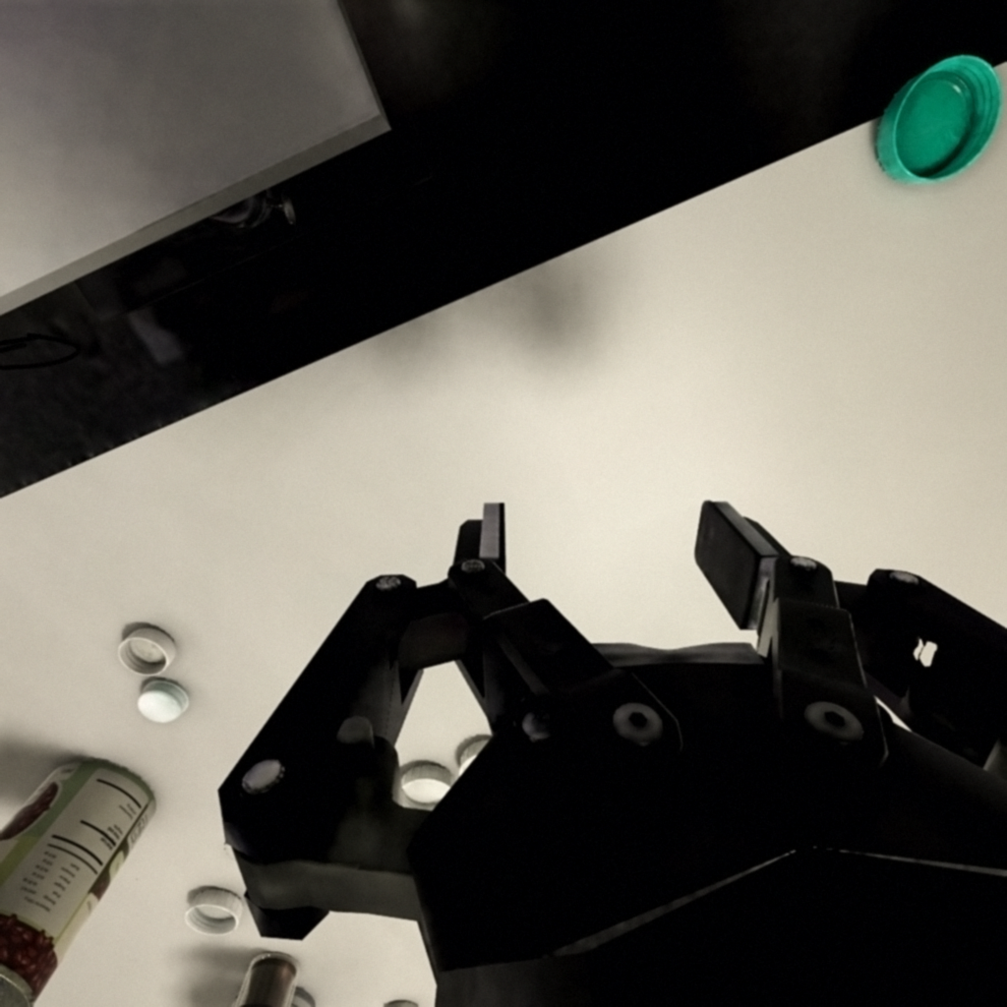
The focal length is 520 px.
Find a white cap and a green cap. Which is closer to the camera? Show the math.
White cap: pixel (214, 914), depth ≈ 41.8 cm
Green cap: pixel (962, 107), depth ≈ 20.9 cm
Comparison: 20.9 < 41.8
Closer: green cap
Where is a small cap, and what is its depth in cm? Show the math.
Pixel: (153, 700)
Edge pixels: (143, 688), (181, 712)
Size in pixels = √((181 − 143)² + (712 − 688)²) = 45 px
Real size ≈ 2.7 cm
Distance from the camera = focal length × real size ÷ size in pixels = 520 × 2.7 ÷ 45 = 31.2 cm
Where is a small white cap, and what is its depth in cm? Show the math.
Pixel: (140, 653)
Edge pixels: (129, 669), (165, 634)
Size in pixels = √((165 − 129)² + (669 − 634)²) = 50 px
Real size ≈ 3.0 cm
Distance from the camera = focal length × real size ÷ size in pixels = 520 × 3.0 ÷ 50 = 31.2 cm
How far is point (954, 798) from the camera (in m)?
0.07
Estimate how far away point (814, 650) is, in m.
0.08
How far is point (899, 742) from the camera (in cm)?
7.6
